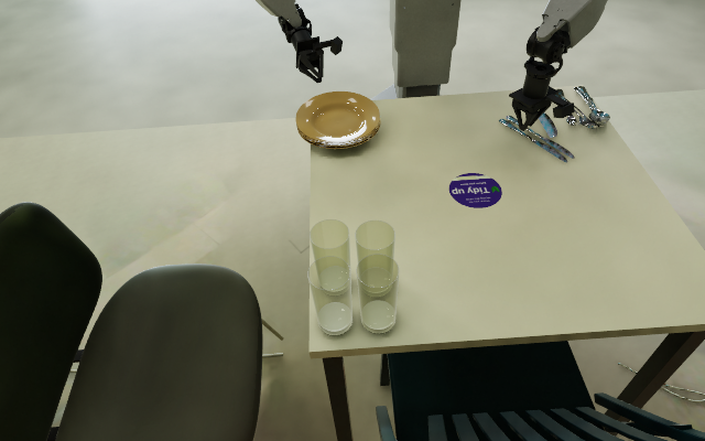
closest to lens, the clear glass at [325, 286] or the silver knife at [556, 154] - The clear glass
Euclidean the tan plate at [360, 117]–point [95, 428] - 95.7 centimetres
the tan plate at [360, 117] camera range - 131.2 centimetres
